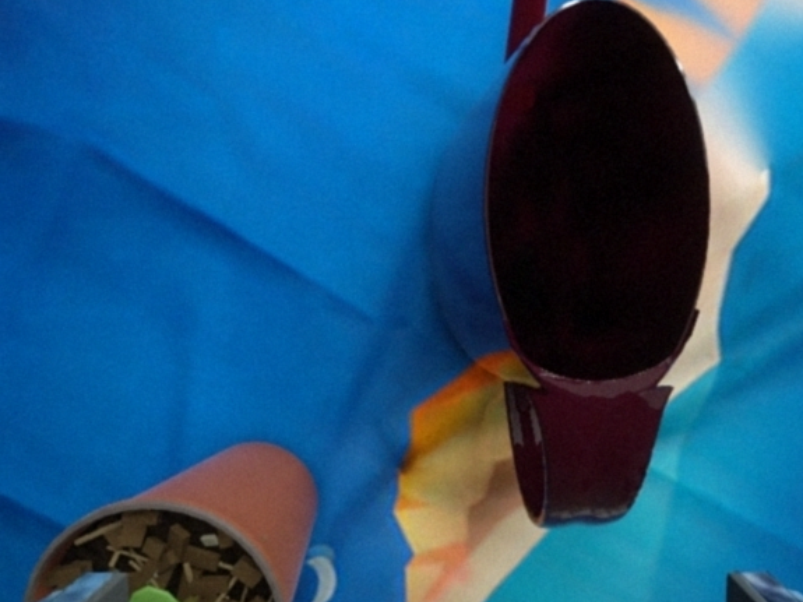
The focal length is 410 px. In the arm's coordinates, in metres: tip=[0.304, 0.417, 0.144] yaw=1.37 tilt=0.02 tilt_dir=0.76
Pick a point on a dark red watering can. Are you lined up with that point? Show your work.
Dark red watering can: at (549, 127)
Where the gripper would land: (437, 361)
Error right in the picture ≈ 0.070 m
Error up in the picture ≈ 0.150 m
Picture right, in the arm's axes = (cos(yaw), sin(yaw)) = (cos(1.37), sin(1.37)) = (0.199, 0.980)
Picture up, in the arm's axes = (-sin(yaw), cos(yaw)) = (-0.980, 0.199)
Move = error right × picture right + error up × picture up = 0.070 × (0.199, 0.980) + 0.150 × (-0.980, 0.199) = (-0.133, 0.098) m
Target = tip + move = (0.304, 0.417) + (-0.133, 0.098) = (0.171, 0.515) m
Length of the move = √((-0.133)² + 0.098²) = 0.165 m
Lined up (within 0.02 m)? 0.165 ≥ 0.02, so no
